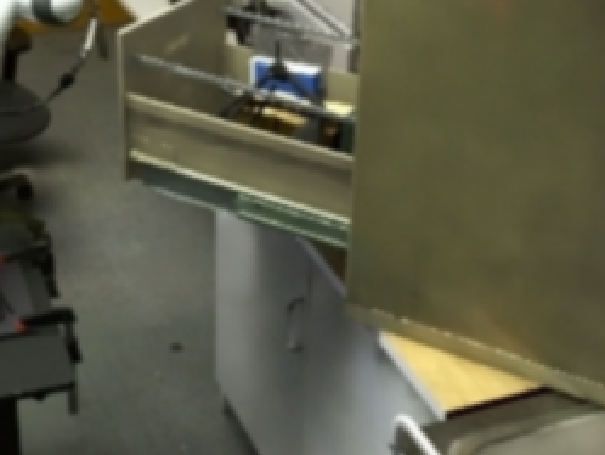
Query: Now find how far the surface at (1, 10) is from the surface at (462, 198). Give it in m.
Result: 0.89 m
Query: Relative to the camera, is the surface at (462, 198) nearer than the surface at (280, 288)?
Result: Yes
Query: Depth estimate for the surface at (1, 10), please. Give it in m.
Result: 2.24 m
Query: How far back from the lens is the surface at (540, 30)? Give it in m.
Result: 1.83 m
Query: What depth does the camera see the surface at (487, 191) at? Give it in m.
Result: 1.99 m
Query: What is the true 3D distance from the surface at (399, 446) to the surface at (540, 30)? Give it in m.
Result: 0.68 m
